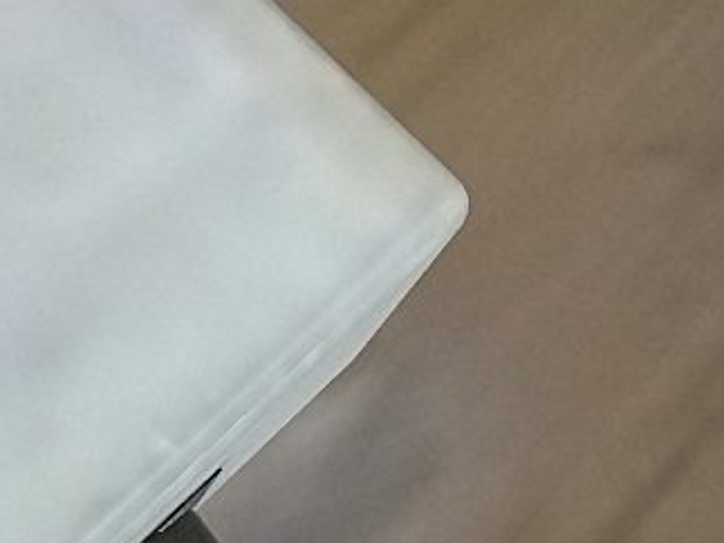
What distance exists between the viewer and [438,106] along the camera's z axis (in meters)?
0.23

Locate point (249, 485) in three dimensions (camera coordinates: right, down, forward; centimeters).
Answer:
(-1.3, 2.4, 20.5)

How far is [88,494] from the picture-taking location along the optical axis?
150mm

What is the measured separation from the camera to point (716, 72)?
0.799ft

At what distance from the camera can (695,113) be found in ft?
0.79

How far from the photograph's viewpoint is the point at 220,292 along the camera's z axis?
16.1 centimetres

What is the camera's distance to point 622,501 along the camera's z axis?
21.7cm

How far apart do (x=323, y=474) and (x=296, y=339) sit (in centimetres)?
5.0

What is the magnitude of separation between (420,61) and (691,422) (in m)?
0.06

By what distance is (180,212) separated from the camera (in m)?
0.16

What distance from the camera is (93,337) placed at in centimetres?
15.6

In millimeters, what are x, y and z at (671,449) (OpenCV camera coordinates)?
(37, 21, 222)

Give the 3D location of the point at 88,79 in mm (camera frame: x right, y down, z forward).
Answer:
(-25, -18, 165)

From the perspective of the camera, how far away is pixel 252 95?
0.17 meters
